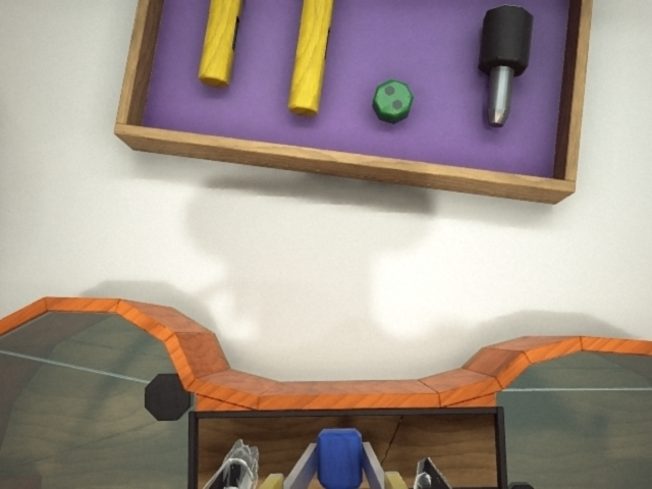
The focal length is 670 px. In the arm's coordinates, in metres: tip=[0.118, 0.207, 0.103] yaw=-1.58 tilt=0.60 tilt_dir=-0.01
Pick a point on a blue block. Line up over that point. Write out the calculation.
Blue block: pixel (331, 472)
Where the gripper would land: (340, 399)
Offset right in the picture: about -0.002 m
Offset up in the picture: about -0.009 m
Picture right, in the arm's axes = (cos(yaw), sin(yaw)) = (cos(-1.58), sin(-1.58)) = (-0.009, -1.000)
Picture up, in the arm's axes = (-sin(yaw), cos(yaw)) = (1.000, -0.009)
Move = offset right * picture right + offset up * picture up = -0.002 * (-0.009, -1.000) + (-0.009) * (1.000, -0.009) = (-0.009, 0.002) m
Target = tip + move = (0.118, 0.207) + (-0.009, 0.002) = (0.109, 0.209) m
Distance to move = sqrt((-0.009)^2 + 0.002^2) = 0.009 m
Lined up before moving (within 0.02 m)? 0.009 < 0.02, so yes
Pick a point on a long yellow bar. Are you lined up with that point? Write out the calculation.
Long yellow bar: pixel (310, 34)
Where the gripper would land: (340, 399)
Offset right in the picture: about -0.007 m
Offset up in the picture: about 0.134 m
Picture right, in the arm's axes = (cos(yaw), sin(yaw)) = (cos(-1.58), sin(-1.58)) = (-0.009, -1.000)
Picture up, in the arm's axes = (-sin(yaw), cos(yaw)) = (1.000, -0.009)
Move = offset right * picture right + offset up * picture up = -0.007 * (-0.009, -1.000) + 0.134 * (1.000, -0.009) = (0.134, 0.006) m
Target = tip + move = (0.118, 0.207) + (0.134, 0.006) = (0.252, 0.213) m
Distance to move = sqrt(0.134^2 + 0.006^2) = 0.134 m
Lined up (within 0.02 m)? 0.134 >= 0.02, so no
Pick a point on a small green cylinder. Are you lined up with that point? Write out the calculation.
Small green cylinder: pixel (393, 102)
Where the gripper would land: (340, 399)
Offset right in the picture: about 0.023 m
Offset up in the picture: about 0.107 m
Picture right, in the arm's axes = (cos(yaw), sin(yaw)) = (cos(-1.58), sin(-1.58)) = (-0.009, -1.000)
Picture up, in the arm's axes = (-sin(yaw), cos(yaw)) = (1.000, -0.009)
Move = offset right * picture right + offset up * picture up = 0.023 * (-0.009, -1.000) + 0.107 * (1.000, -0.009) = (0.107, -0.024) m
Target = tip + move = (0.118, 0.207) + (0.107, -0.024) = (0.225, 0.183) m
Distance to move = sqrt(0.107^2 + (-0.024)^2) = 0.110 m
Lined up (within 0.02 m)? 0.110 >= 0.02, so no
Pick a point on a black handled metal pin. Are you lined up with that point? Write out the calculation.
Black handled metal pin: pixel (511, 24)
Where the gripper would land: (340, 399)
Offset right in the picture: about 0.065 m
Offset up in the picture: about 0.132 m
Picture right, in the arm's axes = (cos(yaw), sin(yaw)) = (cos(-1.58), sin(-1.58)) = (-0.009, -1.000)
Picture up, in the arm's axes = (-sin(yaw), cos(yaw)) = (1.000, -0.009)
Move = offset right * picture right + offset up * picture up = 0.065 * (-0.009, -1.000) + 0.132 * (1.000, -0.009) = (0.131, -0.066) m
Target = tip + move = (0.118, 0.207) + (0.131, -0.066) = (0.249, 0.141) m
Distance to move = sqrt(0.131^2 + (-0.066)^2) = 0.147 m
Lined up (within 0.02 m)? 0.147 >= 0.02, so no
